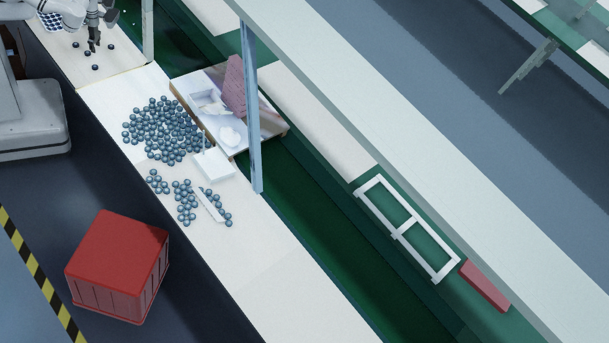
**Question:** depth from camera for the green conveyor belt located at (346, 243)
Answer in m. Just the number.
**Answer:** 1.97

**Question:** depth from camera for the dark round cap located at (149, 148)
Answer in m. Just the number.
**Answer:** 1.92

**Question:** depth from camera for the white box located at (209, 161)
Answer in m. Just the number.
**Answer:** 1.94

**Question:** depth from camera for the point at (194, 242)
Answer in m. Just the number.
**Answer:** 1.77

**Question:** depth from camera for the point at (142, 337)
Answer in m. Just the number.
**Answer:** 2.21

**Question:** depth from camera for the point at (330, 58)
Answer in m. Just the number.
**Answer:** 1.43

